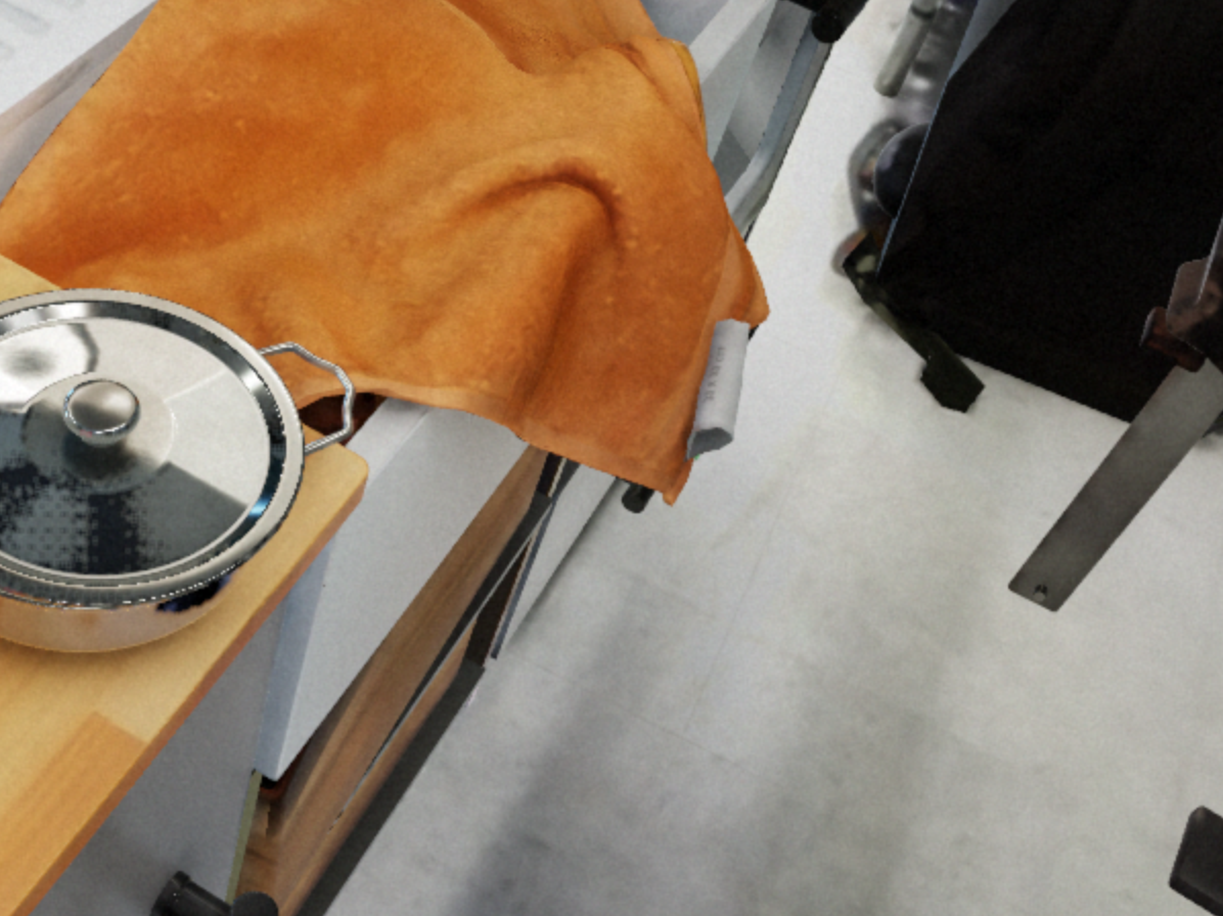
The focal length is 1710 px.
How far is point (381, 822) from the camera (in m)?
0.981
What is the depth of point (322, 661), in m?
0.544
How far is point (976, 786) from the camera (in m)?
1.142
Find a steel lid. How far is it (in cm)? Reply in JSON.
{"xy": [21, 434], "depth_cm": 40.5}
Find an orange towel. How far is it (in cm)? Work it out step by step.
Location: (577, 289)
Opposite edges: (141, 25), (744, 240)
Span in the image = √((744 - 141)² + (240 - 25)²) = 640 px
True span ≈ 21.4 cm
Distance = focal length × true span / span in the image = 1710 × 21.4 / 640 = 57.2 cm
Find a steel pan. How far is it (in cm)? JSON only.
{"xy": [60, 624], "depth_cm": 39.1}
